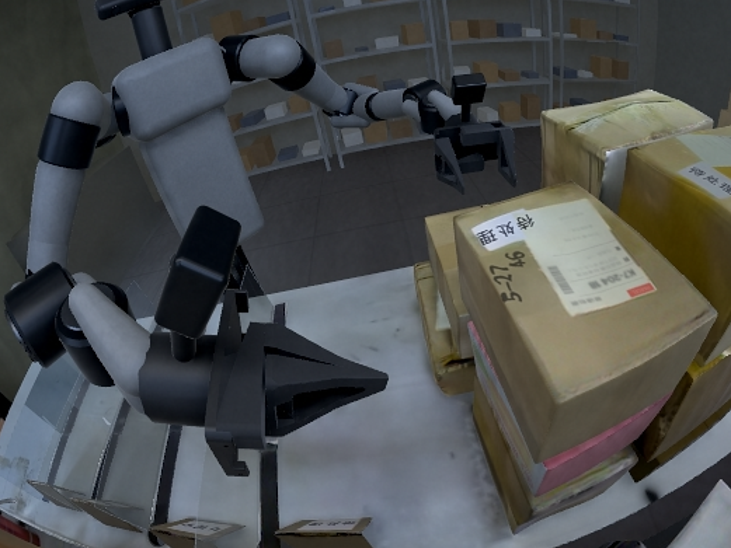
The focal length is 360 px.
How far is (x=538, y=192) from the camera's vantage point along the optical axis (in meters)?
0.317

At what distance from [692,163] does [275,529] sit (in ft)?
2.129

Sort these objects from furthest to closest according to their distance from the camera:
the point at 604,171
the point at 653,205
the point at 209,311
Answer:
the point at 604,171, the point at 653,205, the point at 209,311

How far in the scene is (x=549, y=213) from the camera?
0.953 feet

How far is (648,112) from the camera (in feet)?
0.963

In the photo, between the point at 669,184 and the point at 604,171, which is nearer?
the point at 669,184

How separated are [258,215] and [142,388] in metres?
0.597

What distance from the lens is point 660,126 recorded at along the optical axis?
27.9cm

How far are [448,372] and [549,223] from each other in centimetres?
27.4

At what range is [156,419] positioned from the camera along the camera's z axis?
174 mm

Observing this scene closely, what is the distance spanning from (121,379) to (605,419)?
31.9cm

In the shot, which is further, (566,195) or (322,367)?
(566,195)

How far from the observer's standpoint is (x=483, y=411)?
16.82 inches

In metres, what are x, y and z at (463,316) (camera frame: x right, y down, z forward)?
(0.114, 0.050, 0.406)

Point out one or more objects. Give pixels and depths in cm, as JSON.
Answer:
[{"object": "clear plastic divider", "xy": [118, 498], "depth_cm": 38.9}, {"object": "pink parcel", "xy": [543, 484], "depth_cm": 26.2}, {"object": "pending label card", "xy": [350, 538], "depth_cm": 33.3}, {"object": "brown cardboard parcel", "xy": [582, 370], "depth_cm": 17.5}]

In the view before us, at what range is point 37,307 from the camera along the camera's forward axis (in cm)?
17.4

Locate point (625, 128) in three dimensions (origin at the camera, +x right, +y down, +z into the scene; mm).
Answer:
(277, -156, 291)

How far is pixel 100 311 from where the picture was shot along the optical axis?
0.564ft
